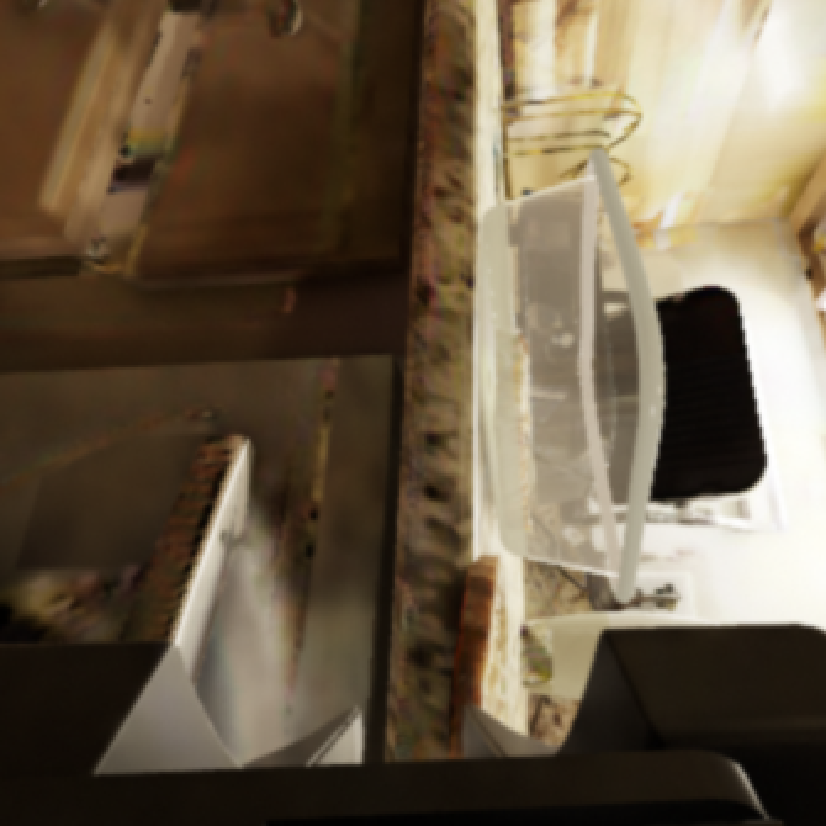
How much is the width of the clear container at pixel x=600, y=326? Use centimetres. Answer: 6.1 centimetres
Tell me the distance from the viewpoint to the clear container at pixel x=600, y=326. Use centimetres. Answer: 19.2 centimetres
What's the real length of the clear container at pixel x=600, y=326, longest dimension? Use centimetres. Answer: 17.1 centimetres
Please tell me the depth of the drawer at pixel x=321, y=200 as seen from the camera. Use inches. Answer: 12.5 inches
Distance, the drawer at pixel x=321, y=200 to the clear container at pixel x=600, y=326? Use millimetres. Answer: 192 millimetres
